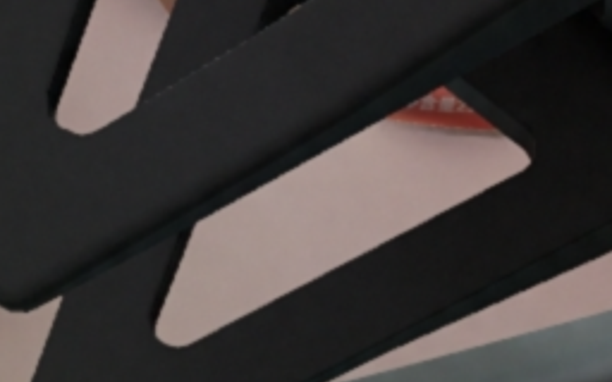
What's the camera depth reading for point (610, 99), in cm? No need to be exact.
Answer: 39
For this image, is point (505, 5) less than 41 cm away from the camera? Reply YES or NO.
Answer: YES
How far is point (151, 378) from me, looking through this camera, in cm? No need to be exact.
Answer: 38
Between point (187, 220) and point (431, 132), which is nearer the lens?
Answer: point (187, 220)
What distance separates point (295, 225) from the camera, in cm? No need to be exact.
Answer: 62
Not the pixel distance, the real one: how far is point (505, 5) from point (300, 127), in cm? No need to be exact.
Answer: 2
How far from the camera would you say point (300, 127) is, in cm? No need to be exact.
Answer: 29
